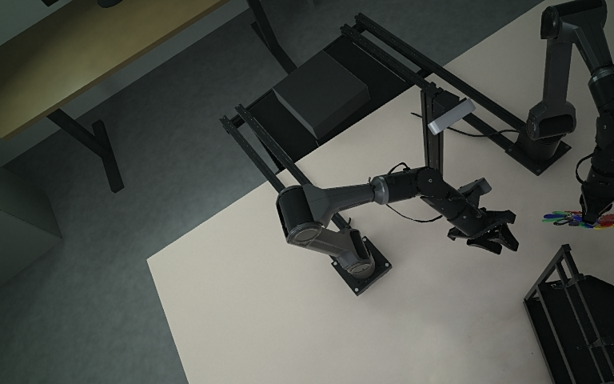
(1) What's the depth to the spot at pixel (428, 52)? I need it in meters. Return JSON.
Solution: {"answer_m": 2.39}
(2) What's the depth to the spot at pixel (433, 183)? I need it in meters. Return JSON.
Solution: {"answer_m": 0.79}
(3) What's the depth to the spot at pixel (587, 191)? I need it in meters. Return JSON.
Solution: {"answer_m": 0.83}
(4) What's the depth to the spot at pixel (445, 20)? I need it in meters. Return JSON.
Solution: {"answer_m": 2.46}
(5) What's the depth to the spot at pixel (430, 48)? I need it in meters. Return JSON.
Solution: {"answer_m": 2.40}
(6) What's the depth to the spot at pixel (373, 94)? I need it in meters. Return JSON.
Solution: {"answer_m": 1.43}
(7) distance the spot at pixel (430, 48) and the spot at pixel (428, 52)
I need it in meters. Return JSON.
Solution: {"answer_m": 0.03}
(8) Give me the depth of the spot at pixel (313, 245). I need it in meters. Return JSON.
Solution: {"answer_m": 0.87}
